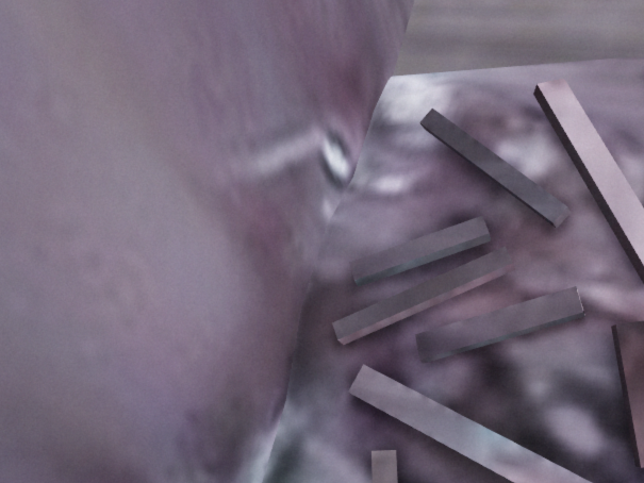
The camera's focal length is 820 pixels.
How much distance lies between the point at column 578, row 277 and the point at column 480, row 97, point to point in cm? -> 14.9cm
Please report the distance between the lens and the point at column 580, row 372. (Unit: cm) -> 41.3cm
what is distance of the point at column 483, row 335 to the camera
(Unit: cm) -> 44.1cm
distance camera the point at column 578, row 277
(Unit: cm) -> 44.2cm
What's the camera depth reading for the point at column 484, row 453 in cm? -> 41.4cm
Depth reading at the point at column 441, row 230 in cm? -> 47.9cm
